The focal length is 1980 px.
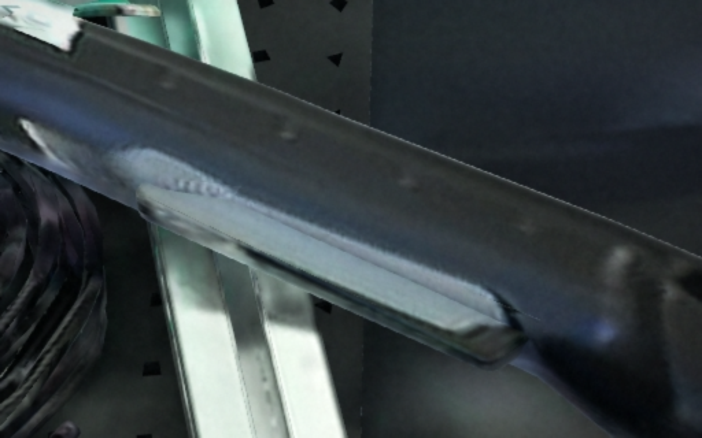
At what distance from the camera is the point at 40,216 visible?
0.587 meters

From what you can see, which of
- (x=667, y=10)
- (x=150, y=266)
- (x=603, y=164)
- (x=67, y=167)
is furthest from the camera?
(x=667, y=10)

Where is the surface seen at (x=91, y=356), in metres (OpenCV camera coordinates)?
(-0.076, 0.040, 0.583)

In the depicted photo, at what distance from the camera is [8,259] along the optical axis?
0.565 m

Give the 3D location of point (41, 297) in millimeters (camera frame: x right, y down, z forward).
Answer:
(-88, 23, 567)

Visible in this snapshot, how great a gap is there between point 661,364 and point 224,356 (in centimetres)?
12.0

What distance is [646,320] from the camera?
1.802 ft

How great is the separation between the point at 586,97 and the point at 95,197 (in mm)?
170

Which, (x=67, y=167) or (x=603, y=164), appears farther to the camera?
(x=603, y=164)

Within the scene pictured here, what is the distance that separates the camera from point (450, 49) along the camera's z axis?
2.240 feet

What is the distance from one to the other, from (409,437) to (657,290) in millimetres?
88

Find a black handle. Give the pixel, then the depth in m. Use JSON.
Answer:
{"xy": [214, 134], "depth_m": 0.532}

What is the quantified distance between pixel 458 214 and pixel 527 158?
0.366 ft

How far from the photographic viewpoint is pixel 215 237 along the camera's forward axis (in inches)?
20.85

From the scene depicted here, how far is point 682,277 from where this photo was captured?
1.833ft

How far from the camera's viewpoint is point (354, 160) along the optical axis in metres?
0.543

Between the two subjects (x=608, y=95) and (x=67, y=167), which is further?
(x=608, y=95)

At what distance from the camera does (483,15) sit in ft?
2.274
